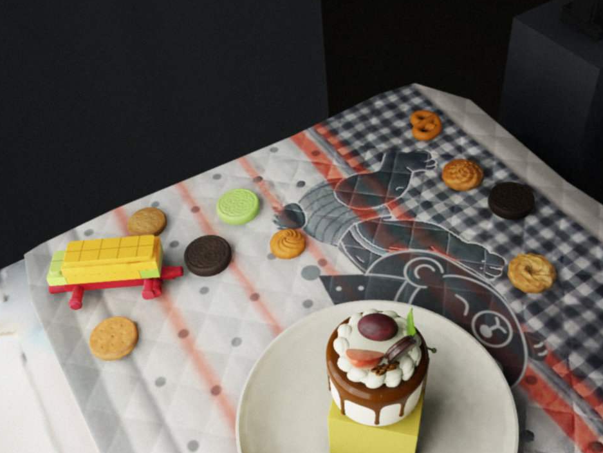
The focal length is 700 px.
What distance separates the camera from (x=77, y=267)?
587 millimetres

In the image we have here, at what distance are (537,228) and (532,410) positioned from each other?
18.2cm

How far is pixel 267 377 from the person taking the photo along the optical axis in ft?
1.728

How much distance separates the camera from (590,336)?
21.53 inches

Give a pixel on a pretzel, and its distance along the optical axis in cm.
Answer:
(434, 131), 71.4 cm

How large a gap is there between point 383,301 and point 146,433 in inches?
8.13

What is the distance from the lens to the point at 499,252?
0.611 m

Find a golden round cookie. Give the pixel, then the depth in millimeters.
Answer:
(110,334), 580 millimeters

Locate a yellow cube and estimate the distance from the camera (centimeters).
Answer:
(394, 437), 44.7 centimeters

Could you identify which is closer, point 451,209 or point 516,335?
point 516,335

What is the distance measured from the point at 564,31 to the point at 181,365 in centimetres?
60.3

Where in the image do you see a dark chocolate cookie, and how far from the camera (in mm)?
[203,258], 623 mm

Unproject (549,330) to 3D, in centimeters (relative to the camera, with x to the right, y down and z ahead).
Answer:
(19.7, 8.3, 55.4)

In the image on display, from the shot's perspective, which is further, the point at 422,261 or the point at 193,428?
the point at 422,261

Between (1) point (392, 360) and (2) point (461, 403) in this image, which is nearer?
(1) point (392, 360)

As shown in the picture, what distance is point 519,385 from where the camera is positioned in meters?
0.524

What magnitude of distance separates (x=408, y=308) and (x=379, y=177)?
0.181 meters

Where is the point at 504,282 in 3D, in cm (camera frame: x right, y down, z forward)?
(17.2, 4.7, 58.9)

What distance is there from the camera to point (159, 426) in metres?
0.527

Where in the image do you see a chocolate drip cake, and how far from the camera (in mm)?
(374,358), 405 mm

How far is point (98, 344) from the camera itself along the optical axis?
1.884 feet

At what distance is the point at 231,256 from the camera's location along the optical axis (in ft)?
2.075

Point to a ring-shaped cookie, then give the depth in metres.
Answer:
(539, 270), 0.583 metres
